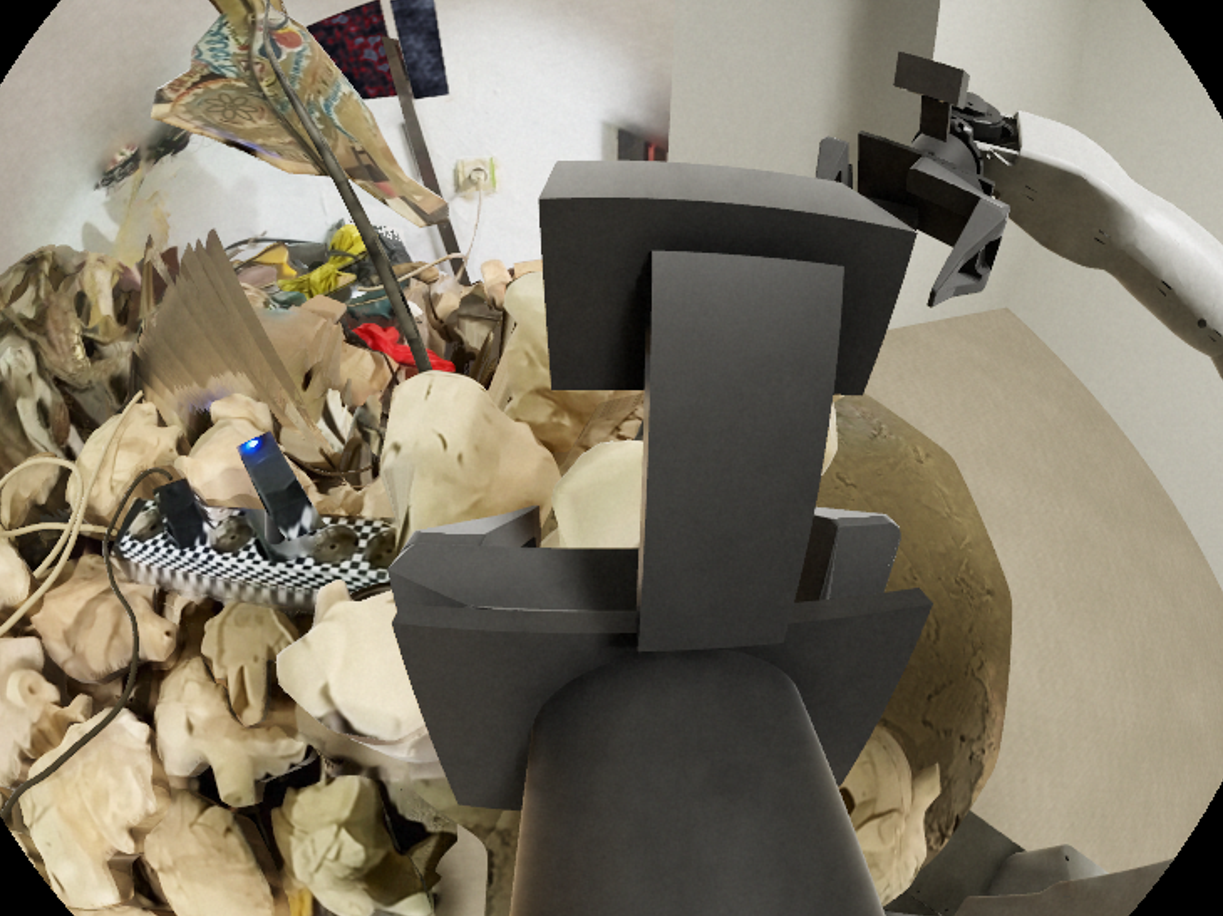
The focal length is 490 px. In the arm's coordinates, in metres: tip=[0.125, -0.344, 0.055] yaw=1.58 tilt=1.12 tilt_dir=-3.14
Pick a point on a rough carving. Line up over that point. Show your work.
Rough carving: at (233, 635)
Spot straight below the gripper: (624, 643)
Gap right in the picture ≈ -0.273 m
Gap up in the picture ≈ -0.023 m
Picture right, in the arm's axes = (cos(yaw), sin(yaw)) = (cos(1.58), sin(1.58)) = (-0.009, 1.000)
Picture up, in the arm's axes = (-sin(yaw), cos(yaw)) = (-1.000, -0.009)
Move = gap right × picture right + gap up × picture up = -0.273 × (-0.009, 1.000) + (-0.023) × (-1.000, -0.009) = (0.025, -0.273) m
Goal = tip + move = (0.125, -0.344) + (0.025, -0.273) = (0.150, -0.617) m
Length of the move = √(0.025² + (-0.273)²) = 0.274 m
Lined up to begin with (within 0.02 m)? 0.274 ≥ 0.02, so no
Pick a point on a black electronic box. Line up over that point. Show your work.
Black electronic box: at (267, 454)
Spot straight below the gripper: (624, 643)
Gap right in the picture ≈ -0.233 m
Gap up in the picture ≈ 0.076 m
Picture right, in the arm's axes = (cos(yaw), sin(yaw)) = (cos(1.58), sin(1.58)) = (-0.009, 1.000)
Picture up, in the arm's axes = (-sin(yaw), cos(yaw)) = (-1.000, -0.009)
Move = gap right × picture right + gap up × picture up = -0.233 × (-0.009, 1.000) + 0.076 × (-1.000, -0.009) = (-0.074, -0.234) m
Goal = tip + move = (0.125, -0.344) + (-0.074, -0.234) = (0.051, -0.578) m
Length of the move = √((-0.074)² + (-0.234)²) = 0.245 m
Lined up to begin with (within 0.02 m)? 0.245 ≥ 0.02, so no
